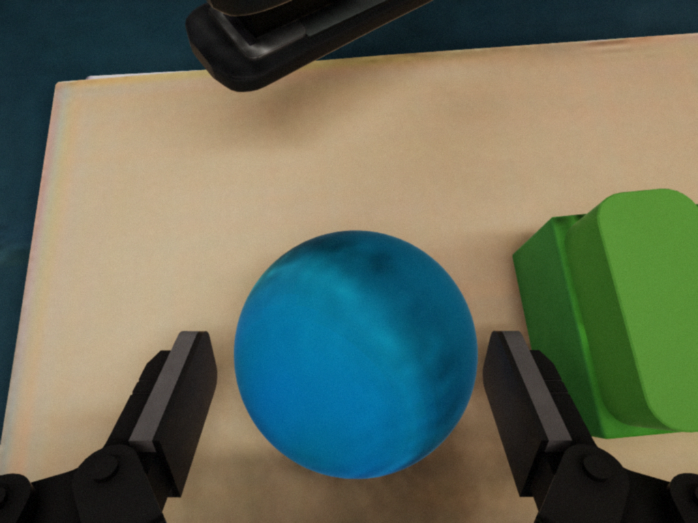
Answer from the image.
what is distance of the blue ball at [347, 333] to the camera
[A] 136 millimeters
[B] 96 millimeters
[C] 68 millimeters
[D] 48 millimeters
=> [B]
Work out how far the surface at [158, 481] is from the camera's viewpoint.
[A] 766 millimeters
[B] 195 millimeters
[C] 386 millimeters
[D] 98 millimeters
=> [D]
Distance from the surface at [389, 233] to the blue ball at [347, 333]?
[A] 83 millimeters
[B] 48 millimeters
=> [A]
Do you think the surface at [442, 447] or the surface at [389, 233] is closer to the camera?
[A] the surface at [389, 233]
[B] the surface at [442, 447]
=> [B]
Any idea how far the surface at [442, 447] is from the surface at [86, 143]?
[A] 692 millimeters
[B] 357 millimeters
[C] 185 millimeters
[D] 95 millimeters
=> [C]
